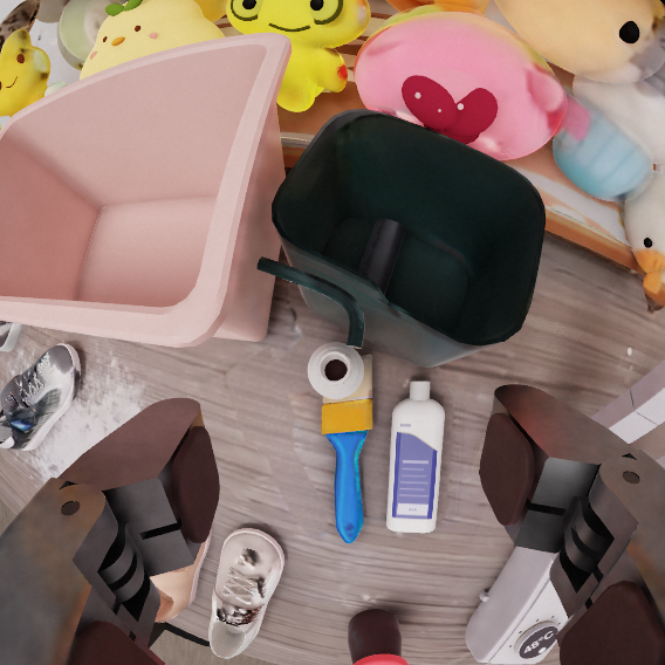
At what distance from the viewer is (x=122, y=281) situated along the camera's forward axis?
323 millimetres

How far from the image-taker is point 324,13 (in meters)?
0.186

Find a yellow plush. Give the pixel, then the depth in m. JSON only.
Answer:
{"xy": [314, 19], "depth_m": 0.194}

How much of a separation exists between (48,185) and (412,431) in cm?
47.0

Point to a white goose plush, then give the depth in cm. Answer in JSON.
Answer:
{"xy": [652, 247], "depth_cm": 21.6}

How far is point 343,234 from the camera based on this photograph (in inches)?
12.52

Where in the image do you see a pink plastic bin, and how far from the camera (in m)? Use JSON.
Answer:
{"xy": [101, 183], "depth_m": 0.295}

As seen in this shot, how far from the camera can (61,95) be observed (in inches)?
6.32

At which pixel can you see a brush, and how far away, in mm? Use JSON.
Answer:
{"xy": [336, 420], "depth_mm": 277}

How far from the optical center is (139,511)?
0.059 metres

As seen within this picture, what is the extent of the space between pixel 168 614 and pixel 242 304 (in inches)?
12.79

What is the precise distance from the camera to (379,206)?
0.292m

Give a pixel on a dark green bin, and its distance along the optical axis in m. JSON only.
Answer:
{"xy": [444, 302], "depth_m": 0.302}

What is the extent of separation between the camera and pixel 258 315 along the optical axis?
0.251 meters

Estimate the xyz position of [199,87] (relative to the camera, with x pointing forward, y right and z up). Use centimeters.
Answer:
(18.7, -10.1, 19.0)

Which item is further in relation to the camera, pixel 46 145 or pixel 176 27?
pixel 46 145

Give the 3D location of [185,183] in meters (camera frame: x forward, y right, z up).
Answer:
(0.309, -0.161, 0.165)

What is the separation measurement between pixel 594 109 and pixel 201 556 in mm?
614

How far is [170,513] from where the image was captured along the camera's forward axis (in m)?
0.064

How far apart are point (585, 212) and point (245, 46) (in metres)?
0.347

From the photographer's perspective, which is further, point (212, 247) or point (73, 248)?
point (73, 248)

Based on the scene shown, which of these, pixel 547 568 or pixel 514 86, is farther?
pixel 547 568
